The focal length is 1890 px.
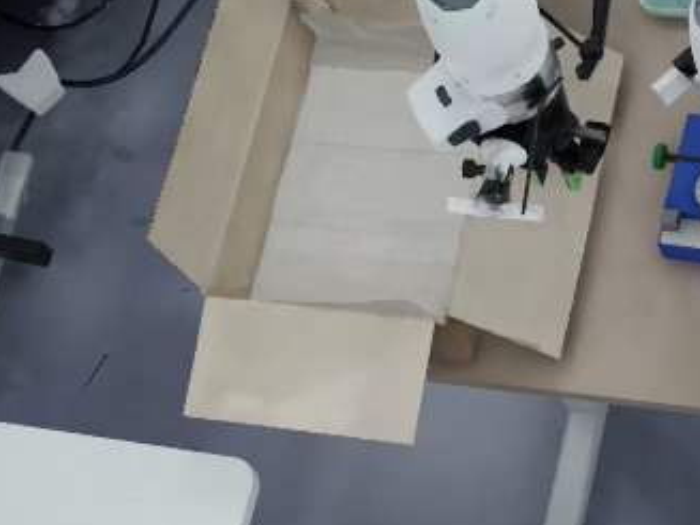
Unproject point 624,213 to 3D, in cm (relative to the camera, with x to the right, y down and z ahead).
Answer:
(27.3, -5.0, 187.6)

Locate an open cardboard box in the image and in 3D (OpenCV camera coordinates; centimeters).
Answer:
(350,354), at (0.0, 8.7, 179.3)

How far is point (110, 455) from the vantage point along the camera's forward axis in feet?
6.415

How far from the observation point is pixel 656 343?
1.804 m

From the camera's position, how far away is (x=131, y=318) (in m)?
3.101

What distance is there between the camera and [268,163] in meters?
1.984

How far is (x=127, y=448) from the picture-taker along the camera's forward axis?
1.952 m

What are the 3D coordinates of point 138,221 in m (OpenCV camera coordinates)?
(-0.349, -0.066, 3.178)

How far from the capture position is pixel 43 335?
10.310ft

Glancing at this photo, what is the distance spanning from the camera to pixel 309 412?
5.875ft

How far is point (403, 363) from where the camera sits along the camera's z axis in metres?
1.771
